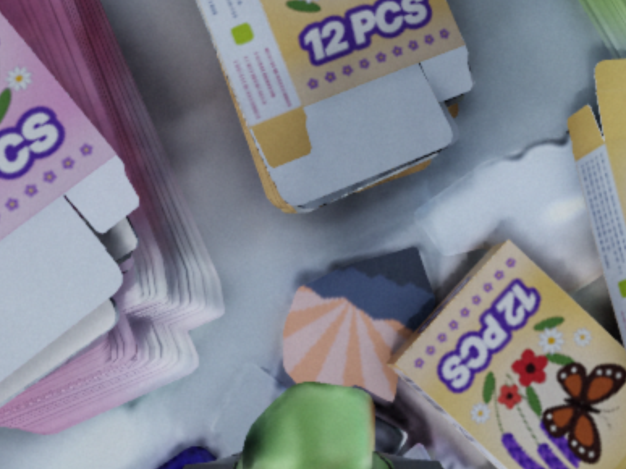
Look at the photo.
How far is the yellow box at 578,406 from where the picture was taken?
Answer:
roughly 332mm
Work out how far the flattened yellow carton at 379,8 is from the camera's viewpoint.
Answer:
roughly 311mm
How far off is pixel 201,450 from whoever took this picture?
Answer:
roughly 335mm
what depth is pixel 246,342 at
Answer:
roughly 340mm
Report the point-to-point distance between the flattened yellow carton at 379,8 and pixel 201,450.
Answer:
roughly 179mm
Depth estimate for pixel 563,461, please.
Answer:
roughly 328mm
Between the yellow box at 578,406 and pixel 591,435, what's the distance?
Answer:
roughly 12mm
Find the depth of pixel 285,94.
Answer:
roughly 306mm
